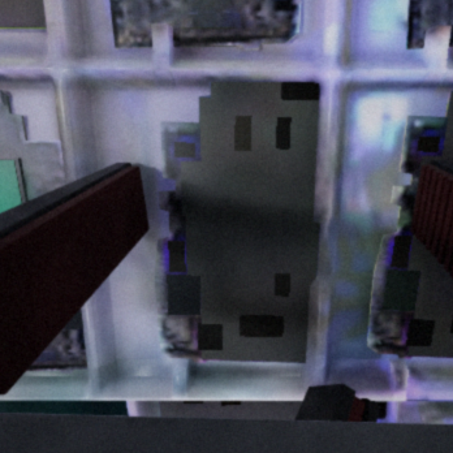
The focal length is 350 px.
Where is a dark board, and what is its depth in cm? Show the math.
Location: (260, 214)
Edge pixels: (238, 82), (238, 361)
Apparent span = 361 - 82 = 279 px
Real span: about 9.3 cm
Distance = focal length * real span / apparent span = 350 * 9.3 / 279 = 11.7 cm
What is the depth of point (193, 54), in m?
0.11
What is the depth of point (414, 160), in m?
0.11
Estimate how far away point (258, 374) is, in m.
0.13
